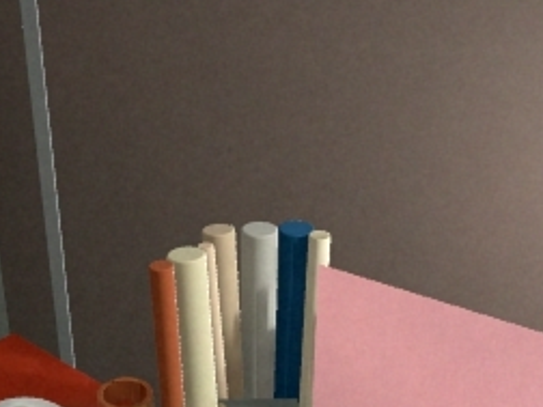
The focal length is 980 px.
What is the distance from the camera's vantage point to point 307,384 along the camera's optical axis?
1.714m

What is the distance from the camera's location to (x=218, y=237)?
158.9cm

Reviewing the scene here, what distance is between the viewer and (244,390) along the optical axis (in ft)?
5.681

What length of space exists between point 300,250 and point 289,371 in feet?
0.785

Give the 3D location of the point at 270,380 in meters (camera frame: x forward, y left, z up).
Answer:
(1.723, 0.003, -0.312)

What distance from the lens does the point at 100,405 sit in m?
1.639

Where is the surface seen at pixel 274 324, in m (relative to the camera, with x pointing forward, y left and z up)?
(1.686, -0.004, -0.208)

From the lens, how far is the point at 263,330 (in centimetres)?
167.1

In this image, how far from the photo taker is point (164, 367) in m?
1.547

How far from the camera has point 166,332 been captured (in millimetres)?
1519

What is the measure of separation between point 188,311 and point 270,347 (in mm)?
220

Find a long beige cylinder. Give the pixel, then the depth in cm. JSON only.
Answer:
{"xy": [216, 317], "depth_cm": 159.7}

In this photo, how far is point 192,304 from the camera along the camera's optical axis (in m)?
1.530
